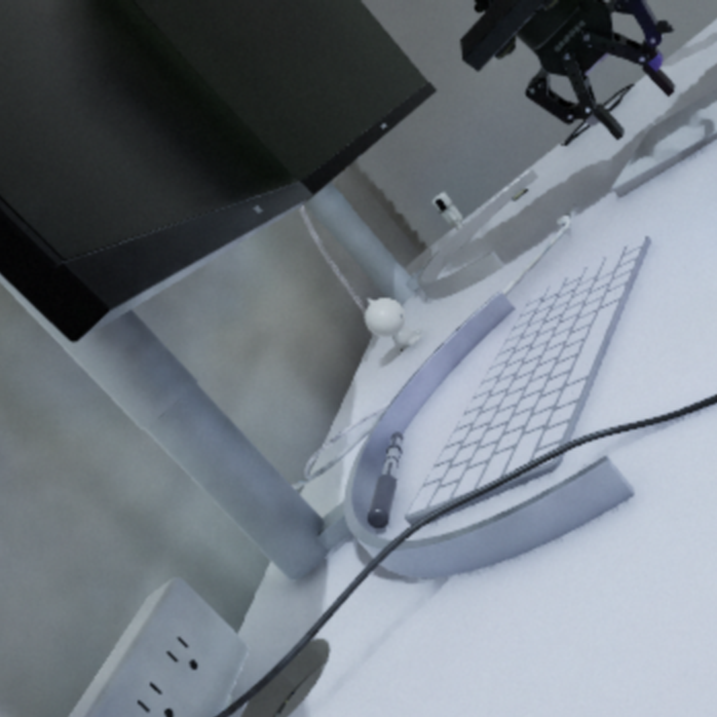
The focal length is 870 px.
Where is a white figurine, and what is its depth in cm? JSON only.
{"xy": [389, 315], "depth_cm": 92.6}
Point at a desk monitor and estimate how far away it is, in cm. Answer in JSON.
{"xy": [111, 206], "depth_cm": 31.0}
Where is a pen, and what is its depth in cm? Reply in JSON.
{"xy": [379, 518], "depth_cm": 54.6}
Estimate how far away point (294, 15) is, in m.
1.083
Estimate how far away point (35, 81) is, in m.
0.345
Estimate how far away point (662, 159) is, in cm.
80.0
